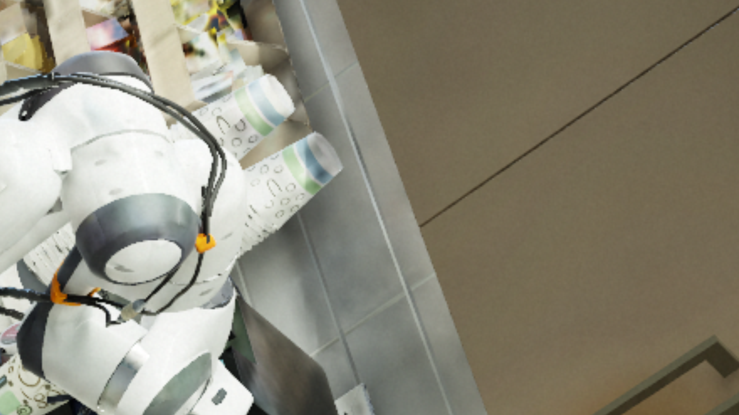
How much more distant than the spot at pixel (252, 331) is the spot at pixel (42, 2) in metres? 0.86 m.
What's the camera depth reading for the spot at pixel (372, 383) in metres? 4.30 m.
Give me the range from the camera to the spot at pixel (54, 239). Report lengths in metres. 4.44 m.
